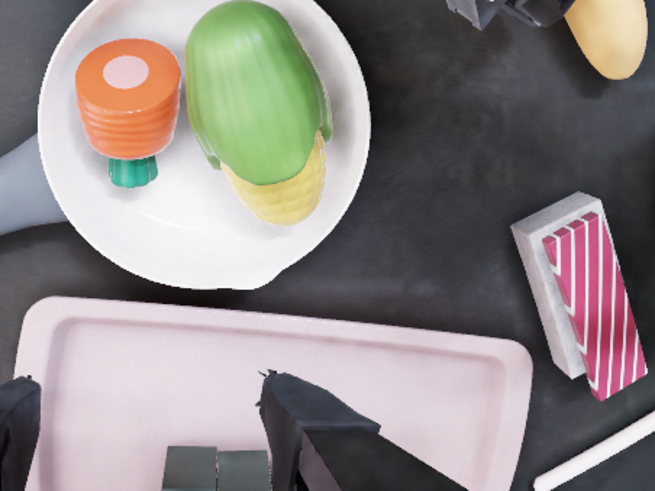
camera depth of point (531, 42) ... 28 cm.
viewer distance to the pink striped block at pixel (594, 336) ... 28 cm.
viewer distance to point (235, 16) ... 21 cm.
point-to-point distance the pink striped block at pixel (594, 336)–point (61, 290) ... 22 cm.
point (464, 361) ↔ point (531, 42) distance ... 13 cm.
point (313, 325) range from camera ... 28 cm.
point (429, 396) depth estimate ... 30 cm.
